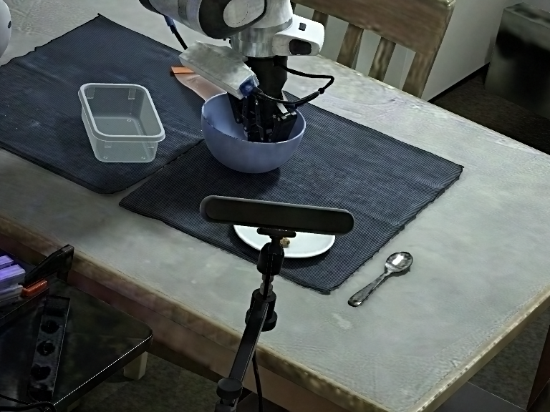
Prompt: Estimate the true distance between the silver spoon at 400,260 and the clear food tub at 136,122. Give it in cm. Say it as you would aloud.
Response: Forty-seven centimetres

Prompt: Distance from camera: which is greater, the spot at 33,54 or the spot at 132,312?
Response: The spot at 33,54

Prompt: How do the spot at 206,187 and the spot at 292,230 compare, which is closer to the camera?
Response: The spot at 292,230

